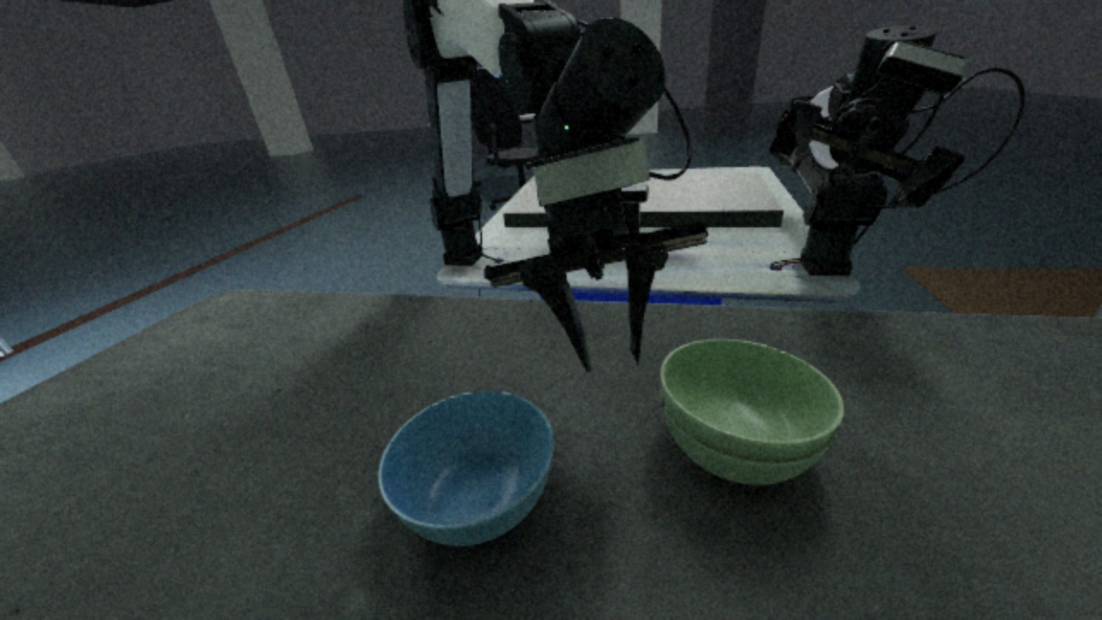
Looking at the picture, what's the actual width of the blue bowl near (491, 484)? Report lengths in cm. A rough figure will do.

13

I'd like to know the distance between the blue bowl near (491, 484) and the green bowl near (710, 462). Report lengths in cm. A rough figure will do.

18

